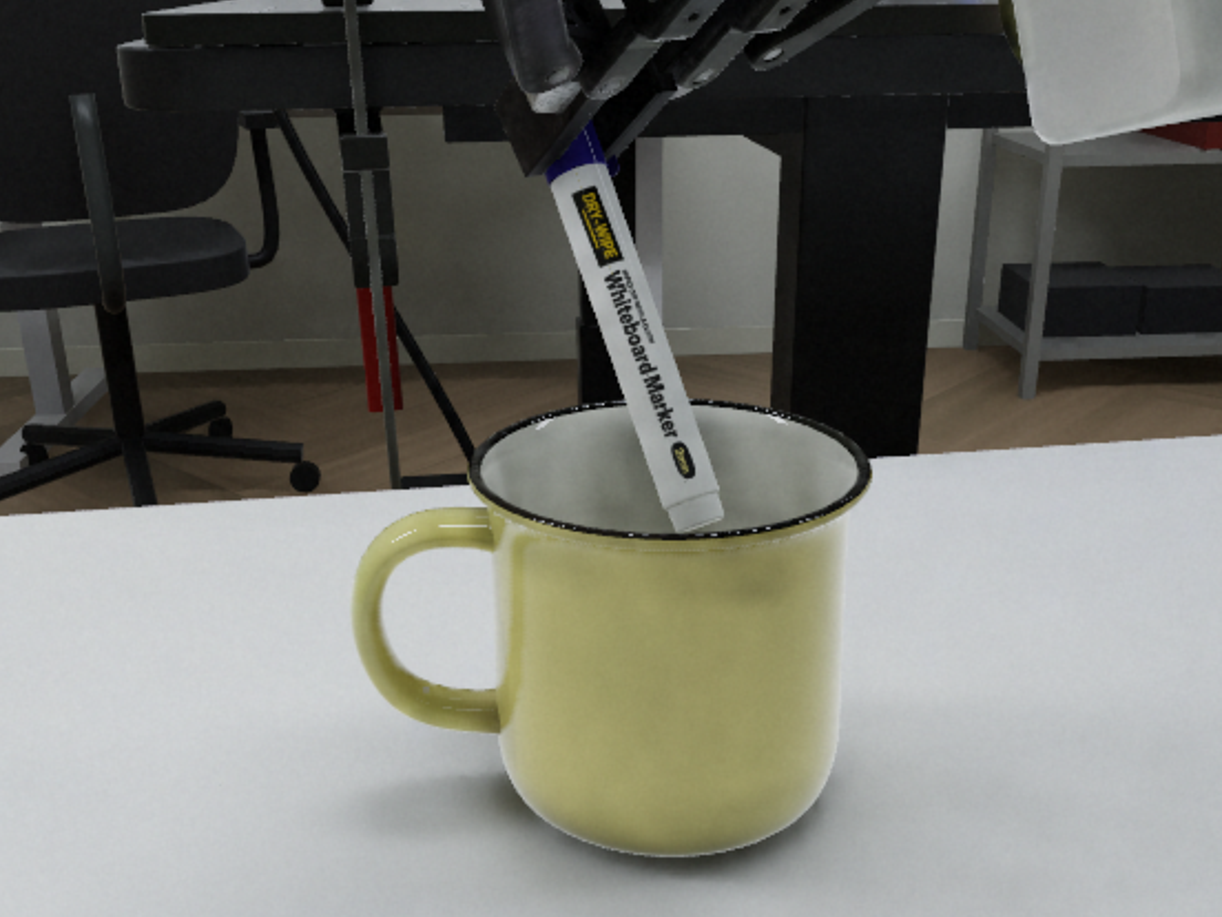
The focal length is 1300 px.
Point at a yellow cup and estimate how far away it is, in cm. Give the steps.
Position in the image: (656, 672)
Endpoints: (352, 585), (843, 648)
Span in pixels = sqrt((843 - 352)**2 + (648 - 585)**2) = 495 px
True span ~ 11.8 cm
Distance = focal length * true span / span in pixels = 1300 * 11.8 / 495 = 31.0 cm
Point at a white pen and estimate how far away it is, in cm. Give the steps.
Position in the image: (576, 187)
Endpoints: (575, 168), (701, 527)
Span in pixels = sqrt((701 - 575)**2 + (527 - 168)**2) = 380 px
True span ~ 9.4 cm
Distance = focal length * true span / span in pixels = 1300 * 9.4 / 380 = 32.2 cm
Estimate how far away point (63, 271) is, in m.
2.076
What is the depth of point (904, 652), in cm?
40.3
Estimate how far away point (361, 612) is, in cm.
31.4
